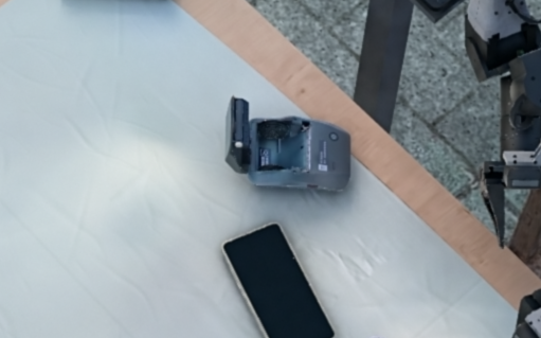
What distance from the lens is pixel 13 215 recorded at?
147.67 inches

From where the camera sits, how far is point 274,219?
376.6 cm

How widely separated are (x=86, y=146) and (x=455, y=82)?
82.3 cm

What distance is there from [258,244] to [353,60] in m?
0.772

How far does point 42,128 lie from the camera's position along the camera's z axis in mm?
3805

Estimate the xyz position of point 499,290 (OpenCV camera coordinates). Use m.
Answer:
(0.275, 0.147, 3.739)

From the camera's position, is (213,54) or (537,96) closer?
(537,96)

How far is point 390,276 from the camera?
12.270 ft

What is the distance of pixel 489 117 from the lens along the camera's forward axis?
442.8 cm

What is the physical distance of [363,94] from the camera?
427.8 cm

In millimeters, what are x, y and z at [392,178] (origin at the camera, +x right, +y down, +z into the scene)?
(149, 12, 3799)

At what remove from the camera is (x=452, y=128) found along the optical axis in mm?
4416

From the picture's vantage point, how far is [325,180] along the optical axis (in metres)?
3.755

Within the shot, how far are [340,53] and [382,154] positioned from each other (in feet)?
2.187

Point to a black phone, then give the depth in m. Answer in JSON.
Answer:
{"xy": [257, 269], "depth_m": 3.722}

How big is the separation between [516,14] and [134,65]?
50.5cm

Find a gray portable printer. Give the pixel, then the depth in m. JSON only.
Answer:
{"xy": [321, 147], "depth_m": 3.766}
